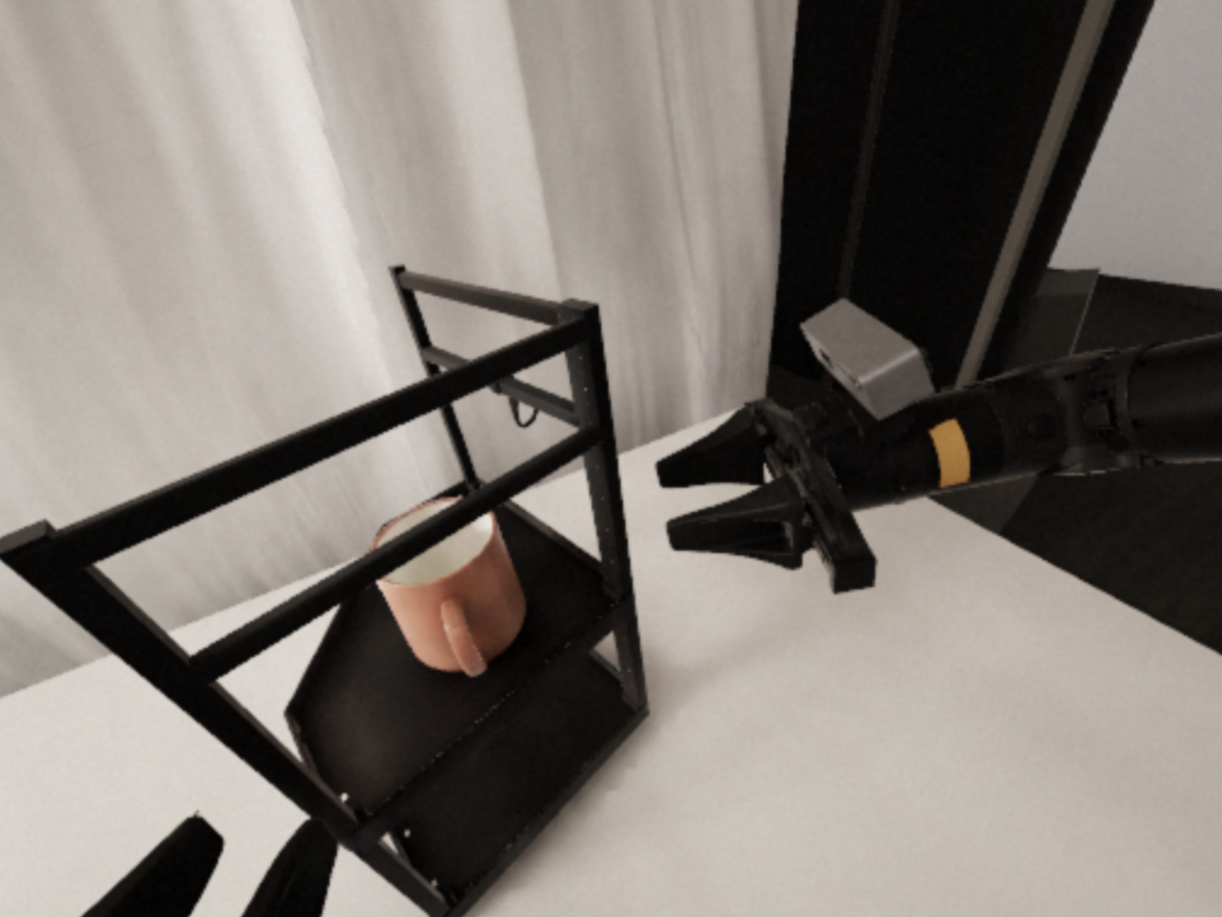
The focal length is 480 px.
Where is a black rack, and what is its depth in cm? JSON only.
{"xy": [444, 736], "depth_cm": 29.5}
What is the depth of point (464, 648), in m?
0.27
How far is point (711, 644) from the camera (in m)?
0.51
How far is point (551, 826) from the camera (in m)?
0.40
